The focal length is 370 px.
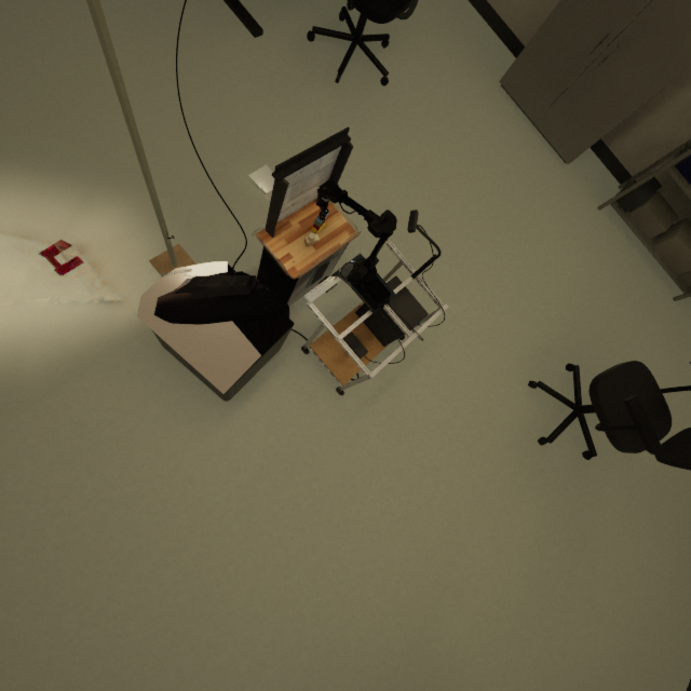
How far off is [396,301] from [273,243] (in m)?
0.631

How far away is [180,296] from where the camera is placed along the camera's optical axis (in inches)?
57.14

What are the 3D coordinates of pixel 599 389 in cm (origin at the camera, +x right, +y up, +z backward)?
(138.9, -23.9, -201.9)

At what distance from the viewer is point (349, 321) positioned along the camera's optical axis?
2.015 meters

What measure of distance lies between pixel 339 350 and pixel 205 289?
0.756 meters

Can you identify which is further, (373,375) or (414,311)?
(414,311)

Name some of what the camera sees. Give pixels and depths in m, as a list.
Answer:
- black jacket (191, 294): 1.463 m

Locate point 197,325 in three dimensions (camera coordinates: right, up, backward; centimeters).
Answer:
(-58.9, 7.9, -146.6)

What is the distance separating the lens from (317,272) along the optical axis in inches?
71.92

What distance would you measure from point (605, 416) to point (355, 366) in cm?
137.5

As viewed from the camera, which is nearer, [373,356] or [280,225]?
[280,225]

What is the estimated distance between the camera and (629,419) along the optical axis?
2032mm

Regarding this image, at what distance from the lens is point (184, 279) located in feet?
4.900

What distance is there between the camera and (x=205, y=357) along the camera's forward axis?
56.97 inches

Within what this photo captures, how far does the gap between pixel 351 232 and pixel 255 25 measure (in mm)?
1888

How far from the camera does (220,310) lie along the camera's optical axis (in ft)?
4.861

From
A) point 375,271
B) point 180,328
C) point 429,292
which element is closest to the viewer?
point 180,328

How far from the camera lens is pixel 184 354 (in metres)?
1.427
